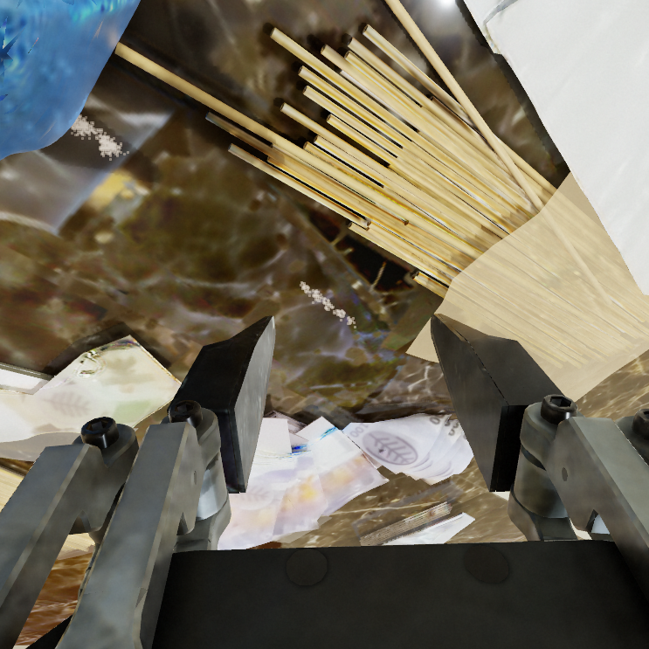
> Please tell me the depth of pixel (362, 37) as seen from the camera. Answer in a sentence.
It's roughly 6.3 inches from the lens.
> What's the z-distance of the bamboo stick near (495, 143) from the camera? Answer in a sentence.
Its depth is about 7.5 inches.
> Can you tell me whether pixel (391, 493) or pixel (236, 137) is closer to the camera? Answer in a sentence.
Pixel (236, 137) is the nearer one.
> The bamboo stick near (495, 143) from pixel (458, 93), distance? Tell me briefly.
About 1.2 inches, straight-line.
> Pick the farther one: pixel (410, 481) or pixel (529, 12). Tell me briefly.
Farther: pixel (410, 481)
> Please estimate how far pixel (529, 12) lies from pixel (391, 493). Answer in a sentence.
They're about 16.4 inches apart.
